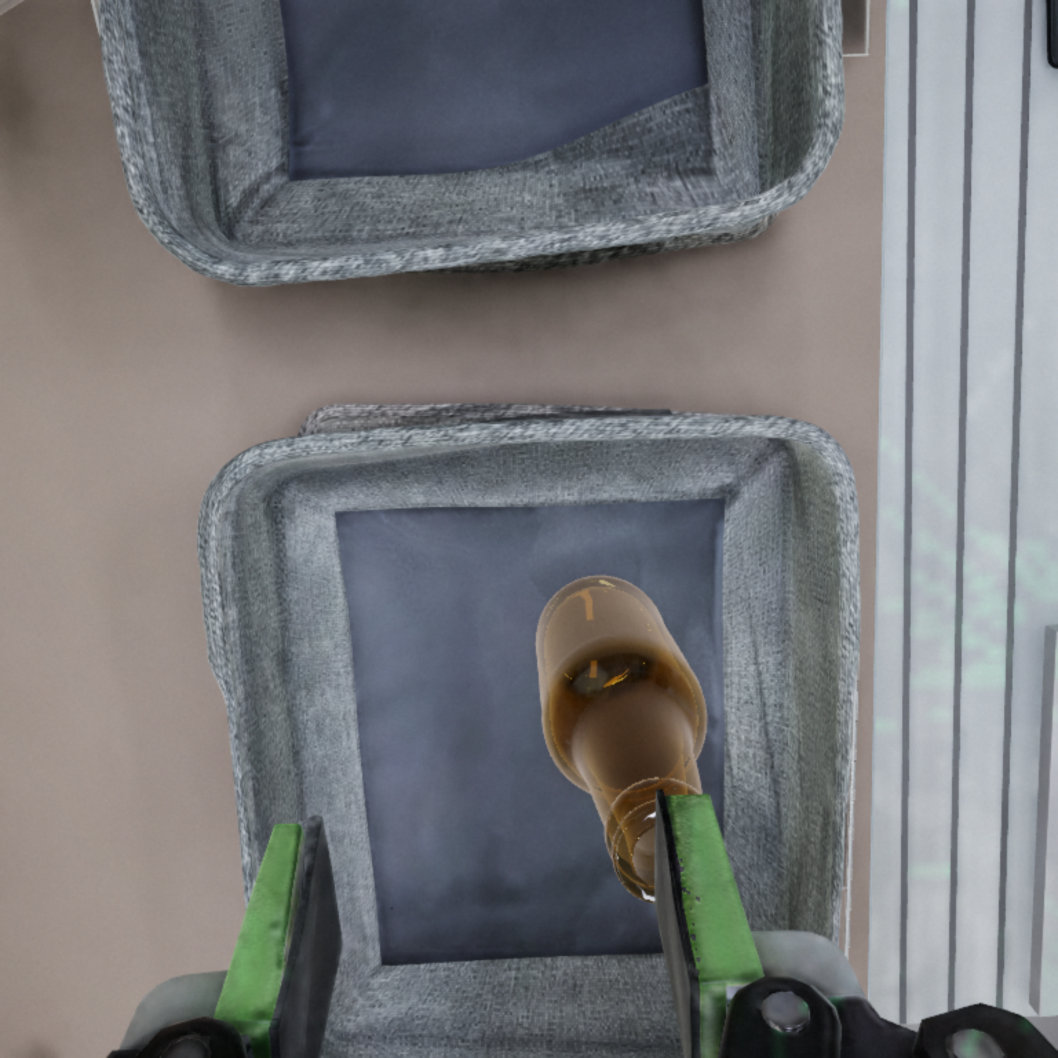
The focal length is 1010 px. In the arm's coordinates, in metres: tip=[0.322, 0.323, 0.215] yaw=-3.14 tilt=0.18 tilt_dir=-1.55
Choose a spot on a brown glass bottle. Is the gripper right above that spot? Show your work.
Brown glass bottle: pixel (638, 685)
Going straight down, the gripper lands at: (504, 537)
Error right in the picture: about 0.040 m
Error up in the picture: about -0.025 m
Picture right, in the arm's axes = (cos(yaw), sin(yaw)) = (cos(-3.14), sin(-3.14)) = (-1.000, -0.002)
Picture up, in the arm's axes = (-sin(yaw), cos(yaw)) = (0.002, -1.000)
Move = error right * picture right + error up * picture up = 0.040 * (-1.000, -0.002) + (-0.025) * (0.002, -1.000) = (-0.040, 0.025) m
Target = tip + move = (0.322, 0.323) + (-0.040, 0.025) = (0.282, 0.348) m
Length of the move = sqrt((-0.040)^2 + 0.025^2) = 0.047 m
Lined up (within 0.02 m)? 0.047 >= 0.02, so no
